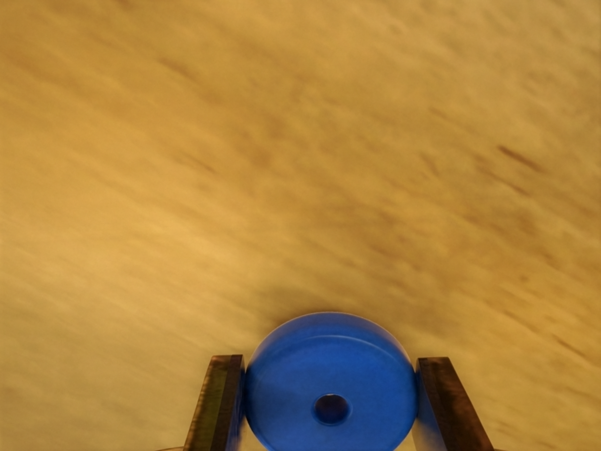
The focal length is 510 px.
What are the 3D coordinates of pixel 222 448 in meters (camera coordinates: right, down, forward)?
(-0.013, 0.037, 0.086)

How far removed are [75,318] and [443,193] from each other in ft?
0.317

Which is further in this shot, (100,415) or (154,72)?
(100,415)

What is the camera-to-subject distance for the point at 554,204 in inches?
4.75

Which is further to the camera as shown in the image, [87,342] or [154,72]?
[87,342]

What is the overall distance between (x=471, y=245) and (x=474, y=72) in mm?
41

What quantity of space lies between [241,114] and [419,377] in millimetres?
69

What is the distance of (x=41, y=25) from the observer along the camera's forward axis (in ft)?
0.352

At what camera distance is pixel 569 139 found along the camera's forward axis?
116 mm

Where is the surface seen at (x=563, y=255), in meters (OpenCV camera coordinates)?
(0.064, 0.007, 0.125)

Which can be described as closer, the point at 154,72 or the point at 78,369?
the point at 154,72

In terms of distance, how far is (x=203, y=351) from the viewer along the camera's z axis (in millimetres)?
134

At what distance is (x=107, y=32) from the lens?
4.25 inches

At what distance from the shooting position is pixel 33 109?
113 millimetres

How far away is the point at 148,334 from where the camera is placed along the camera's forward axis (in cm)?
13.2

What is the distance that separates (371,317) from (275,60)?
67 millimetres

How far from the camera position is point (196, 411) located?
9.5 cm
